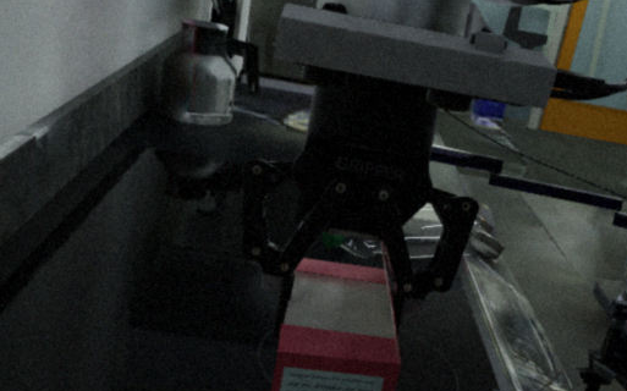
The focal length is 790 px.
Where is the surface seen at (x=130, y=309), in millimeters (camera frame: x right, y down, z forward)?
(-189, 118, 817)

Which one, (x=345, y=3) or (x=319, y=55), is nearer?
(x=319, y=55)

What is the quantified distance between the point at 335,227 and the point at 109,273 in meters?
0.495

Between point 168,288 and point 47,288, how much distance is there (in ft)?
0.410

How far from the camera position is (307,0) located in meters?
1.990

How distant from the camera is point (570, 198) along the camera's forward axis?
1.260m

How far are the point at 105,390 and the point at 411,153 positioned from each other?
0.381 meters

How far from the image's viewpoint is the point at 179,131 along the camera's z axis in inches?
59.79

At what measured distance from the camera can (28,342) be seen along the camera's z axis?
0.729 meters

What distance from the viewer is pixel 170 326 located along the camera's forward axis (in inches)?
31.35

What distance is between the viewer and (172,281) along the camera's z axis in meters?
0.894

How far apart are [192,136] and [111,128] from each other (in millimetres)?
176

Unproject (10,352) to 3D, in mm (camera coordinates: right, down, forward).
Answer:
(-270, 141, 709)

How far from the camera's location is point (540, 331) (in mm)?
1026

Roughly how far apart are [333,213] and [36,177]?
0.669 metres

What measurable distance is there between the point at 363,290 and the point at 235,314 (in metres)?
0.373

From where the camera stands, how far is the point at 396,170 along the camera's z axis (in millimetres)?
459

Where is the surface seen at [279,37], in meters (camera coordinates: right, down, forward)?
(-0.015, -0.073, 0.369)

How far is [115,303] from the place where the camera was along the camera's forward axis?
82.5 centimetres
